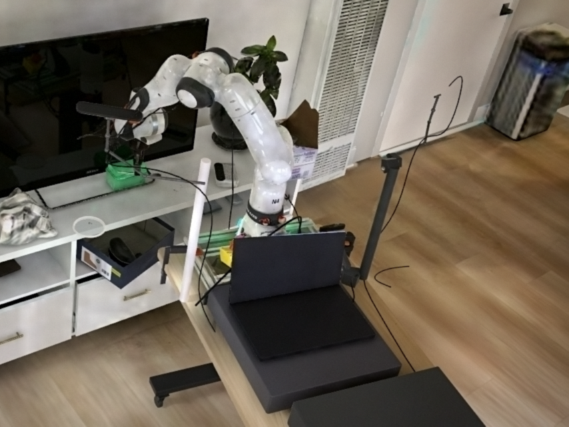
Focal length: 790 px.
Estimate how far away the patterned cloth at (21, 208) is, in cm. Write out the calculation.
Real size: about 19.7 cm
Opposite edges: (16, 187), (29, 241)
Size in pixels = sqrt((29 - 16)^2 + (241 - 187)^2) = 56 px
Depth = focal length * real size / size in pixels = 790 * 19.7 / 56 = 277.9 cm
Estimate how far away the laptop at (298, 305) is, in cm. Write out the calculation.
Real size: about 34.6 cm
Opposite edges: (284, 234), (308, 351)
Size in pixels = sqrt((308 - 284)^2 + (351 - 234)^2) = 119 px
Depth = focal length * real size / size in pixels = 790 * 34.6 / 119 = 229.7 cm
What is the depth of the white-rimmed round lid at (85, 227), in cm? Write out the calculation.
Real size: about 11.8 cm
Opposite edges: (72, 227), (105, 227)
Size in pixels = 105 - 72 = 33 px
Depth = focal length * real size / size in pixels = 790 * 11.8 / 33 = 282.5 cm
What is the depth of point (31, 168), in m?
2.858
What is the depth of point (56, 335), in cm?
301.8
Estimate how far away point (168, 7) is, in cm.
313.9
